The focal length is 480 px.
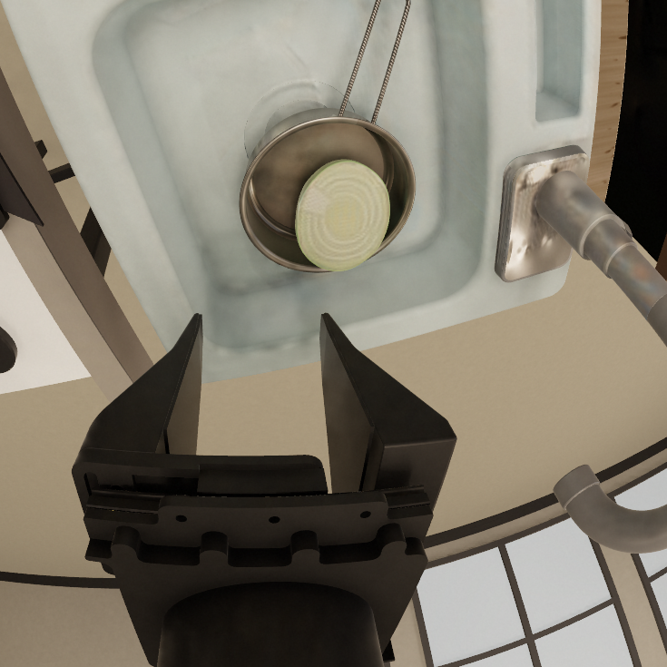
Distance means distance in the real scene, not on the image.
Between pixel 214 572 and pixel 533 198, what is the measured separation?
0.741 feet

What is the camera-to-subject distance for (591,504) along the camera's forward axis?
179 millimetres

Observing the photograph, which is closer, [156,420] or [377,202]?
[156,420]

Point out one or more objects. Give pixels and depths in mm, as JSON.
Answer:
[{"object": "green toy vegetable", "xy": [344, 202], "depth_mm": 251}, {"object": "metallic container", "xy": [258, 201], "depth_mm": 273}]

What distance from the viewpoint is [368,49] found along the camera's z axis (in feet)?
0.718

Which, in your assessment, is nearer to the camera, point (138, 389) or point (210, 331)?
point (138, 389)

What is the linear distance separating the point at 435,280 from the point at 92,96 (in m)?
0.227

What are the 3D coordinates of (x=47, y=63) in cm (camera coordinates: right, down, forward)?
(-11.0, -10.3, 14.0)

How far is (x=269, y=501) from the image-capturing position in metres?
0.099

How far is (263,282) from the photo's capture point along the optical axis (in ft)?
1.050

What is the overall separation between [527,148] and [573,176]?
30 mm

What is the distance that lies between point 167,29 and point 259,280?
175 mm

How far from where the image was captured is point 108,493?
3.99 inches

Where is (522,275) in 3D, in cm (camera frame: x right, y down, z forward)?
(11.6, -3.1, 27.5)

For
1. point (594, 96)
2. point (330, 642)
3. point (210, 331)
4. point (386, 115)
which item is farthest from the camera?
point (210, 331)

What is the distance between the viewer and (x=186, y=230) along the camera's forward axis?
0.258 m

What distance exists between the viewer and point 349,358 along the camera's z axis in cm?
15.4

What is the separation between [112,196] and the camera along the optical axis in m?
0.191
